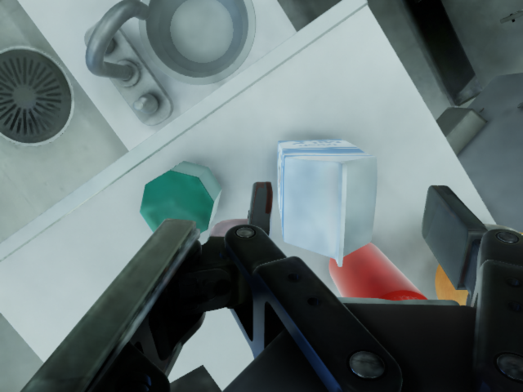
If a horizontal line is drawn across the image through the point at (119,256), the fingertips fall above it.
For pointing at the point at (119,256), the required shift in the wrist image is down.
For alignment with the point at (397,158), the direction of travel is right.
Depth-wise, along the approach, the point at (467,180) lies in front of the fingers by 0.09 m.
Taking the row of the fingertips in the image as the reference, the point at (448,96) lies above it.
